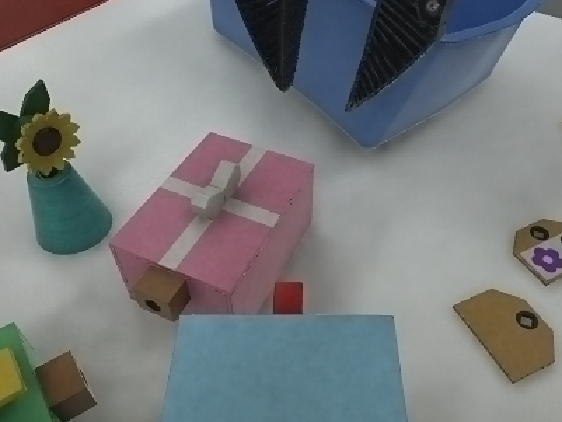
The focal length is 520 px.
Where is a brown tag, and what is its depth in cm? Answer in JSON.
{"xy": [480, 316], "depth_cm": 30.5}
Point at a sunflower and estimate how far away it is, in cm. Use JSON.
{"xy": [28, 131], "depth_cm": 27.0}
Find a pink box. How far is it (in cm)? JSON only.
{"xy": [189, 229], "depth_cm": 28.0}
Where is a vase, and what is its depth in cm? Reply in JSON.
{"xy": [69, 222], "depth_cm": 32.2}
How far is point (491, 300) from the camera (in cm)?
31.3
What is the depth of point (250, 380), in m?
0.174
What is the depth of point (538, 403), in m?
0.274
